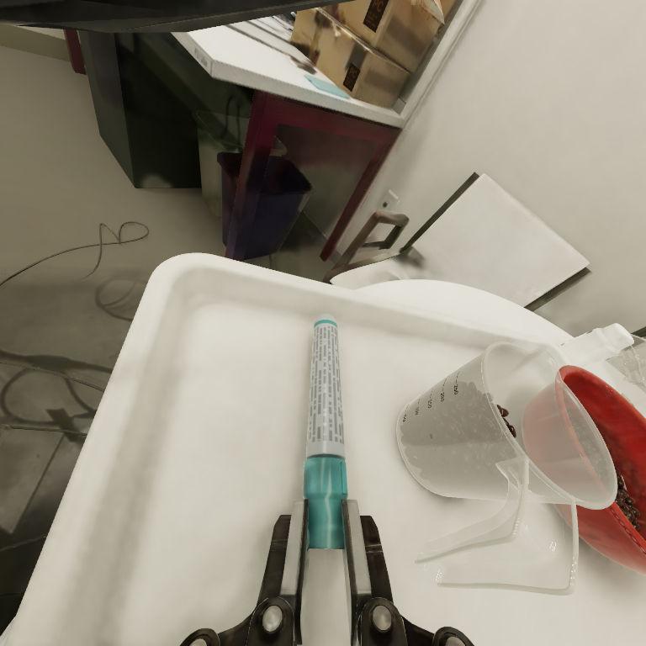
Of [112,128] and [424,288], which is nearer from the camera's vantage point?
[424,288]

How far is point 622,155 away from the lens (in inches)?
27.17

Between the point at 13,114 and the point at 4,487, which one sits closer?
the point at 4,487

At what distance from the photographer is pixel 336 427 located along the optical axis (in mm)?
136

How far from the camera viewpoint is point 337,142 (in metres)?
1.248

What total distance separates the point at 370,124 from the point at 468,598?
3.589ft

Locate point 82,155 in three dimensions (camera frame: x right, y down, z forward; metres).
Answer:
(-1.105, -0.769, 1.185)

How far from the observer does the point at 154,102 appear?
1.003 metres

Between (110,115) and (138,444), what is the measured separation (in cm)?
157.8

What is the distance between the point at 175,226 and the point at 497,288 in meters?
1.340

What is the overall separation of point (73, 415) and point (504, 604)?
0.931 m

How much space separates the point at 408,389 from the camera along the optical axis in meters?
0.221

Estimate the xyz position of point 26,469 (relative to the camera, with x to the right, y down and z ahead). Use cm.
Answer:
(-68.2, 33.8, 59.5)

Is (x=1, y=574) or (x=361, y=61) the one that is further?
(x=361, y=61)

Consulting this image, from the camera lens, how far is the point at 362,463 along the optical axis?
169 millimetres

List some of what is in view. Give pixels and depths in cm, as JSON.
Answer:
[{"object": "white bottle", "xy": [583, 352], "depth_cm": 37.1}, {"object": "clear measuring jug", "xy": [568, 457], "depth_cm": 14.9}]

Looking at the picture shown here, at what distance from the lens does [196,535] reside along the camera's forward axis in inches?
4.65

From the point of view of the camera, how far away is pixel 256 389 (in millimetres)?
167
